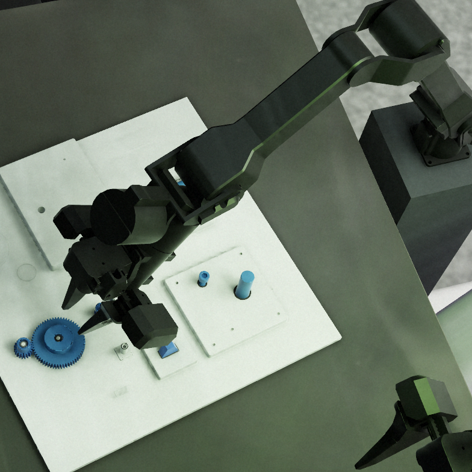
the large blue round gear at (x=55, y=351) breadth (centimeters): 6
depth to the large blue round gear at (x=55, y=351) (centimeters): 139
